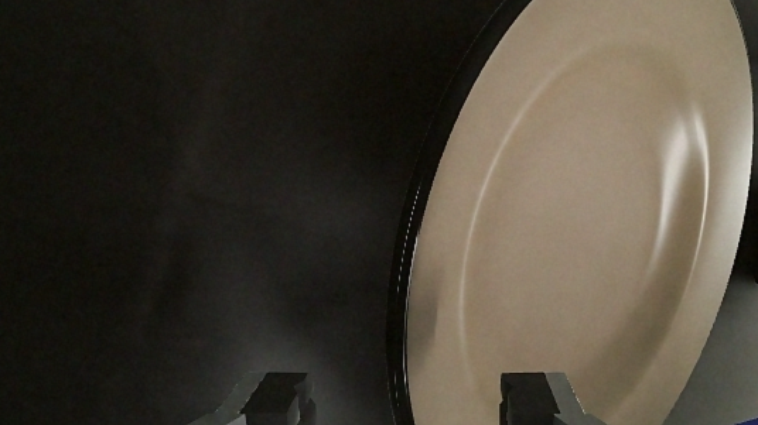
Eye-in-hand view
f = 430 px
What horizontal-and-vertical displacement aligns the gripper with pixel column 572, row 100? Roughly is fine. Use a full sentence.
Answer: The gripper is lined up with pixel column 572, row 100 once it moves 6cm to the right and 7cm up.
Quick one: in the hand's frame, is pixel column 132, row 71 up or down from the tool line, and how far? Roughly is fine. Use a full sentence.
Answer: In the eye-in-hand camera, the up/down gap between the gripper's aim and pixel column 132, row 71 is 8cm up.
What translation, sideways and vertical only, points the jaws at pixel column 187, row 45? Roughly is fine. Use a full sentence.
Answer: Centering the claw on pixel column 187, row 45 means moving it 6cm to the left and 8cm up.
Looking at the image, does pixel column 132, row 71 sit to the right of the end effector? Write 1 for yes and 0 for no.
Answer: 0
